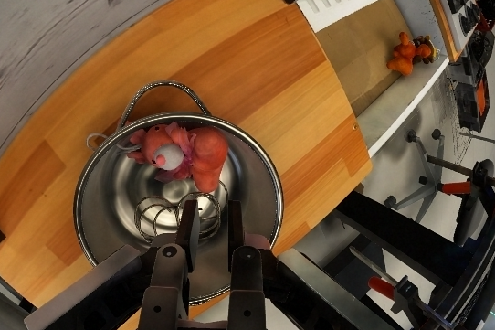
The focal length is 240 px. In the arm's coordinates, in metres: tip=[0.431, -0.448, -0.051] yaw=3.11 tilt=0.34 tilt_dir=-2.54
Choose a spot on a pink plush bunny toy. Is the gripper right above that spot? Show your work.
Pink plush bunny toy: pixel (170, 148)
Going straight down, the gripper lands at: (200, 188)
Error right in the image ~ -0.022 m
Error up in the image ~ 0.039 m
Image right, in the arm's axes = (cos(yaw), sin(yaw)) = (cos(3.11), sin(3.11)) = (-1.000, 0.032)
Image up, in the arm's axes = (-sin(yaw), cos(yaw)) = (-0.032, -1.000)
Move = error right * image right + error up * image up = -0.022 * (-1.000, 0.032) + 0.039 * (-0.032, -1.000) = (0.021, -0.040) m
New position = tip + move = (0.431, -0.448) + (0.021, -0.040) = (0.452, -0.488) m
Distance to move = sqrt(0.021**2 + (-0.040)**2) = 0.045 m
Lined up (within 0.02 m)? 0.045 >= 0.02, so no
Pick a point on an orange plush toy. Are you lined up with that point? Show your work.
Orange plush toy: pixel (399, 62)
Going straight down, the gripper lands at: (200, 188)
Error right in the image ~ 0.330 m
Error up in the image ~ 0.157 m
Image right, in the arm's axes = (cos(yaw), sin(yaw)) = (cos(3.11), sin(3.11)) = (-1.000, 0.032)
Image up, in the arm's axes = (-sin(yaw), cos(yaw)) = (-0.032, -1.000)
Move = error right * image right + error up * image up = 0.330 * (-1.000, 0.032) + 0.157 * (-0.032, -1.000) = (-0.335, -0.146) m
New position = tip + move = (0.431, -0.448) + (-0.335, -0.146) = (0.096, -0.594) m
Distance to move = sqrt((-0.335)**2 + (-0.146)**2) = 0.365 m
Lined up (within 0.02 m)? 0.365 >= 0.02, so no
